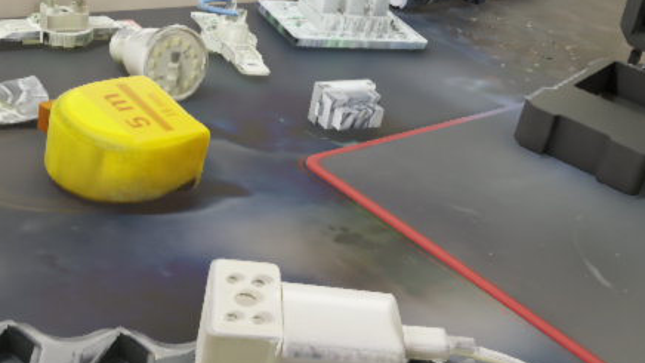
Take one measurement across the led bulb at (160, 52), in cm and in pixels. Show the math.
Physical size: about 6.1 cm
Endpoints: (119, 28), (204, 77)
Size in pixels = sqrt((204 - 119)^2 + (77 - 28)^2) = 98 px
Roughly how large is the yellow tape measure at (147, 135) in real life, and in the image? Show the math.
Physical size: about 7.4 cm
Endpoints: (44, 156), (205, 125)
Size in pixels = sqrt((205 - 44)^2 + (156 - 125)^2) = 164 px
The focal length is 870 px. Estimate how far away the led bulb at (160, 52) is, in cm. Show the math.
Distance = focal length * physical size / size in pixels = 870 * 6.1 / 98 = 54.2 cm
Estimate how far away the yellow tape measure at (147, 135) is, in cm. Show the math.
Distance = focal length * physical size / size in pixels = 870 * 7.4 / 164 = 39.3 cm
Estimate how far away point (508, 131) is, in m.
0.59
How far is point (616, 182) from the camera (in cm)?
54.7
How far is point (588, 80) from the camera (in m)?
0.65
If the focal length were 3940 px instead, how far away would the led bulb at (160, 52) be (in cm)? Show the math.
Distance = focal length * physical size / size in pixels = 3940 * 6.1 / 98 = 245.2 cm
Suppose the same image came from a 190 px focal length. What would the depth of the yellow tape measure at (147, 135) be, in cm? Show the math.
Distance = focal length * physical size / size in pixels = 190 * 7.4 / 164 = 8.6 cm
